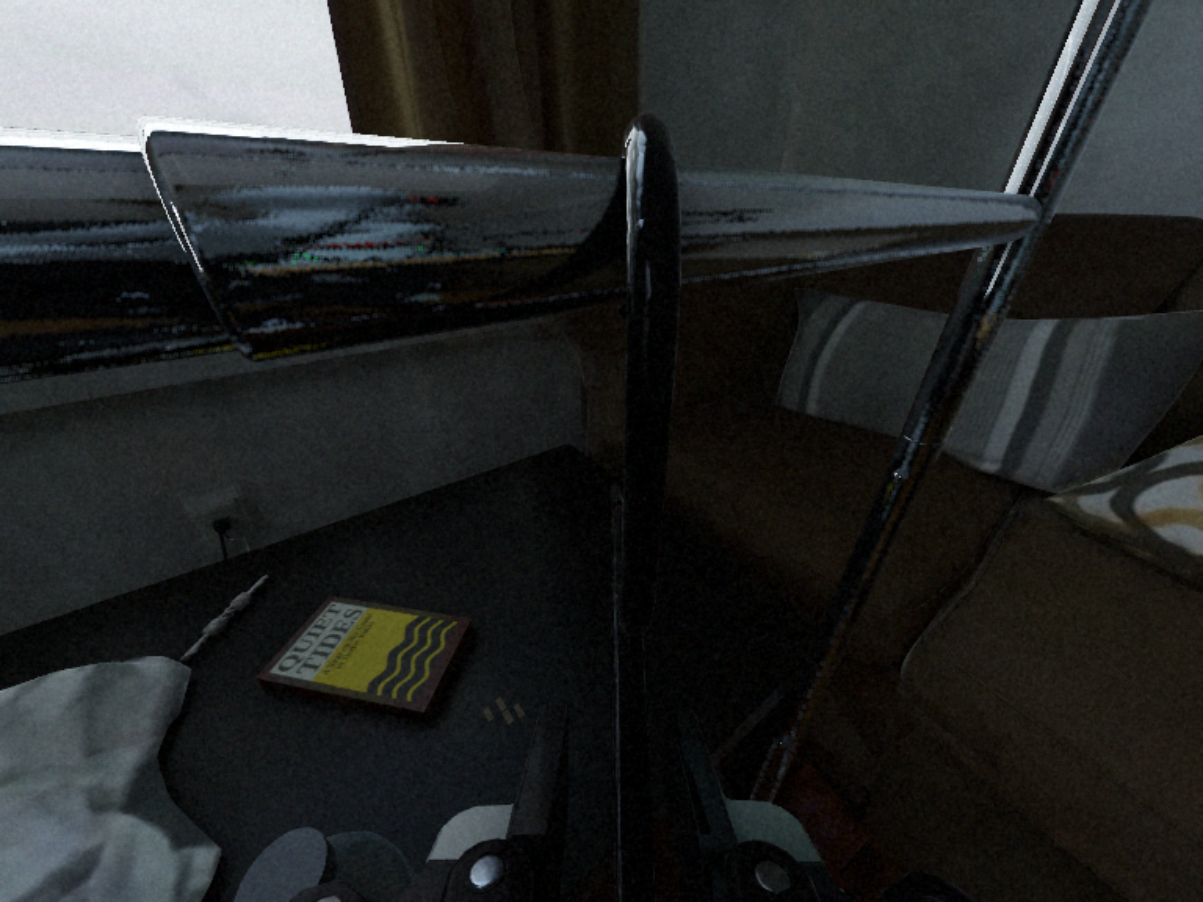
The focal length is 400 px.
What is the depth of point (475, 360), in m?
1.076
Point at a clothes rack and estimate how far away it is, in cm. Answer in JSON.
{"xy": [478, 218], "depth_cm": 4.2}
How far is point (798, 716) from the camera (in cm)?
41.4
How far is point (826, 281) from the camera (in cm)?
106.2
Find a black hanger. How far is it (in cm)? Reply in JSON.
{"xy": [660, 204], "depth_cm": 4.8}
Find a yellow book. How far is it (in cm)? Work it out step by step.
Pixel: (378, 672)
Opposite edges: (352, 707), (375, 603)
Size in the image = sqrt((375 - 352)^2 + (707 - 603)^2) = 107 px
True size ≈ 11.3 cm
Depth = focal length * true size / size in the image = 400 * 11.3 / 107 = 42.2 cm
